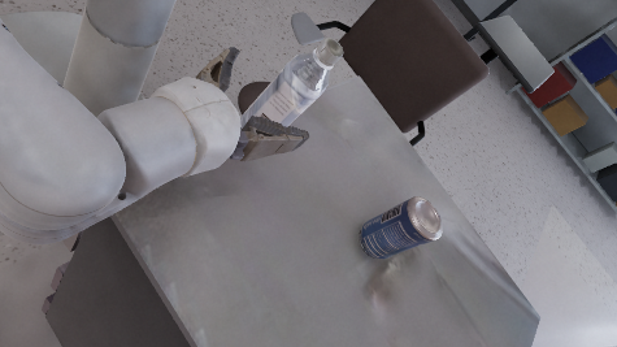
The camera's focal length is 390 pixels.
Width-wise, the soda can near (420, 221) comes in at six centimetres.
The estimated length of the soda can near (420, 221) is thirteen centimetres.
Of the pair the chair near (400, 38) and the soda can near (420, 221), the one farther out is the chair.
